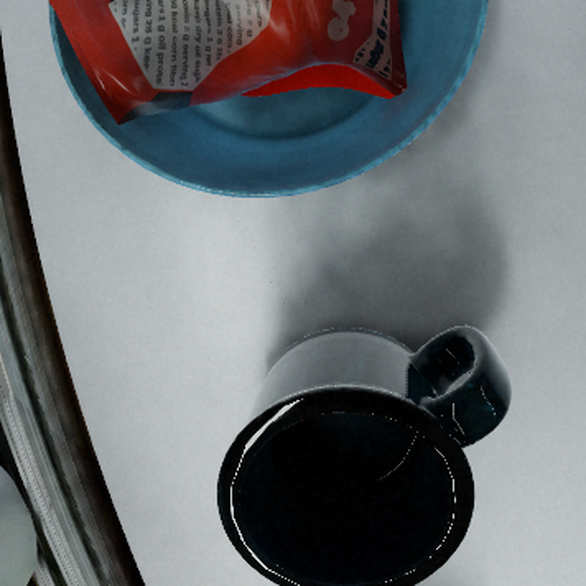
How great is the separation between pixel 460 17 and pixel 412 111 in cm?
4.3

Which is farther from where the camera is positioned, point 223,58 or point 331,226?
point 331,226

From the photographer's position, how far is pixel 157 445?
335 mm

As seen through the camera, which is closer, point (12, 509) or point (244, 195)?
point (244, 195)

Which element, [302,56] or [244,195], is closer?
[302,56]

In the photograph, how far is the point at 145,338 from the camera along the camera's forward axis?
31.9cm

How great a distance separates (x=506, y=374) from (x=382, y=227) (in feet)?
0.313

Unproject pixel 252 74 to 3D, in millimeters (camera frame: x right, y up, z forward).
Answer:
(-16, 81, 214)

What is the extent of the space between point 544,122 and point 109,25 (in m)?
0.207

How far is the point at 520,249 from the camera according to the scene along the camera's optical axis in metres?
0.288

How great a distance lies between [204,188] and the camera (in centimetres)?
22.8

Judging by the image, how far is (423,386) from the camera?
10.26 inches

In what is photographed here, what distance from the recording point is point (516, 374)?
0.998 feet

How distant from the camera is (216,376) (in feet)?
1.051

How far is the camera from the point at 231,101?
28.3 centimetres

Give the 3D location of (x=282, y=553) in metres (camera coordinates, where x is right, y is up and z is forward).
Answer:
(-0.006, -0.114, 0.248)

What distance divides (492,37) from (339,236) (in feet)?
0.411
